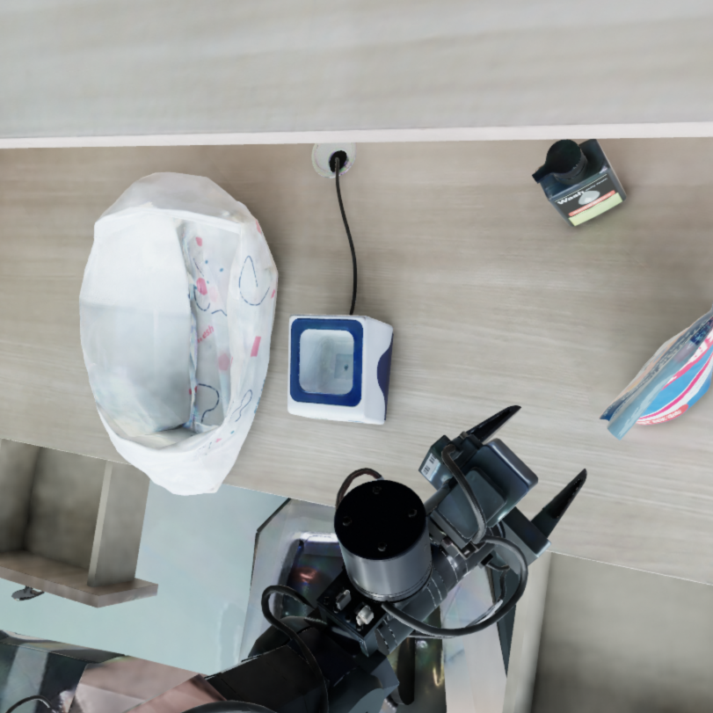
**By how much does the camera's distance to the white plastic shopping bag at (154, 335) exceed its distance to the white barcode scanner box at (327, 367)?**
~0.142 meters

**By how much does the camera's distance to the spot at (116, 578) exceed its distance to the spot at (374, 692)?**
~0.652 meters

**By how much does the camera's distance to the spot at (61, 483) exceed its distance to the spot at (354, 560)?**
~0.780 meters

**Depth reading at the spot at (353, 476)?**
~0.579 meters

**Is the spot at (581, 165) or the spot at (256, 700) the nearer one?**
The spot at (256, 700)

